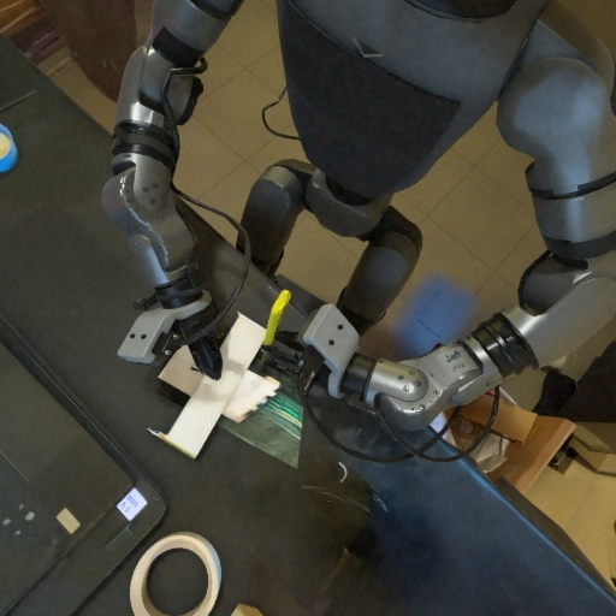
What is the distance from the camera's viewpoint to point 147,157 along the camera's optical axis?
1.274ft

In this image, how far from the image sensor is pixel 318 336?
35.9 cm

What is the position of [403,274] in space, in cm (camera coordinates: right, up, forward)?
(16.4, 5.7, 64.6)

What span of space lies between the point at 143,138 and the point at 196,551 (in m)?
0.46

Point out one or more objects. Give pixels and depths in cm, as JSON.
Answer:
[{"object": "green rectangular panel", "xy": [273, 428], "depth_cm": 49.8}, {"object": "off-white jagged panel", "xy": [249, 395], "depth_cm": 50.0}, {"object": "cream masking tape roll", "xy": [207, 557], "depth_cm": 43.7}, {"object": "white strip", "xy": [207, 408], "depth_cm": 48.6}, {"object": "yellow utility knife", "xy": [280, 302], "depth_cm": 39.8}]

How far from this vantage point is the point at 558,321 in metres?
0.35

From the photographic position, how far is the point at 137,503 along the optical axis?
444 millimetres

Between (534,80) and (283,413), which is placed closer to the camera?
(534,80)

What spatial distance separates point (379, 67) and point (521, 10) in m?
0.10

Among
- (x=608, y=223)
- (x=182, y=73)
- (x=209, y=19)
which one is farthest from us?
(x=182, y=73)

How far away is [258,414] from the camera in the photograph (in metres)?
0.50

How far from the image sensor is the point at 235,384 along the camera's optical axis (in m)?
0.50

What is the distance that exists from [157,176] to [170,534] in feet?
1.36

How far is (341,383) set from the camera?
405mm

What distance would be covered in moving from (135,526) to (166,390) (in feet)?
0.52

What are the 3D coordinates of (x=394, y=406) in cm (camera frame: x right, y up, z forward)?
(8.5, -9.6, 37.1)

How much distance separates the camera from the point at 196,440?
18.63 inches

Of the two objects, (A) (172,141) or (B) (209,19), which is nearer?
(B) (209,19)
